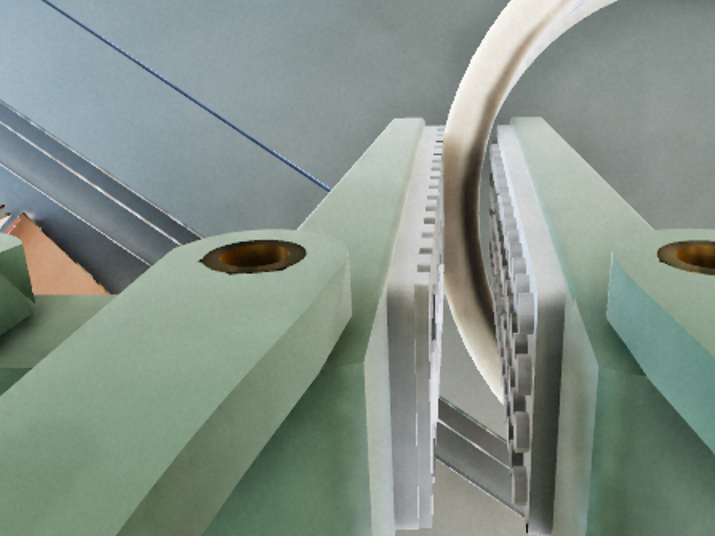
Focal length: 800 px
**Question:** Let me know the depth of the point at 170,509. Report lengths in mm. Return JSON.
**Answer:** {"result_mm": 27}

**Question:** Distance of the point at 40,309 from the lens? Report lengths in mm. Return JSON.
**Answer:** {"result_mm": 53}

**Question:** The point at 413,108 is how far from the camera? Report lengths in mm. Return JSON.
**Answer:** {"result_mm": 168}

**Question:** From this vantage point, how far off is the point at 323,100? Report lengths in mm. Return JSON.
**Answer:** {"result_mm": 170}

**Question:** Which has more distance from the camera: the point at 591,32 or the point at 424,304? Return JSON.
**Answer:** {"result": "point at 591,32"}

